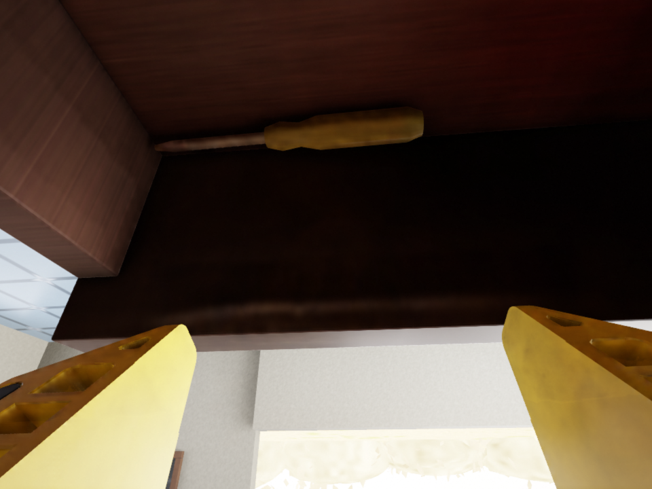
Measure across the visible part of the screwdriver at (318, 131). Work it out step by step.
Physical size ~ 14.3 cm
Opposite edges: (154, 146), (423, 123)
Size in pixels = sqrt((423 - 154)**2 + (146 - 123)**2) = 270 px
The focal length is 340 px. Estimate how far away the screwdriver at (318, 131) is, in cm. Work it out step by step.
Distance = focal length * physical size / size in pixels = 340 * 14.3 / 270 = 18.0 cm
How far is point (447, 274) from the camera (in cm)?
14.5
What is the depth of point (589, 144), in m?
0.178
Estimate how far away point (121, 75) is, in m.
0.159
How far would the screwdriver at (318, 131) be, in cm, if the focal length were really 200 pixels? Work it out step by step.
Distance = focal length * physical size / size in pixels = 200 * 14.3 / 270 = 10.6 cm
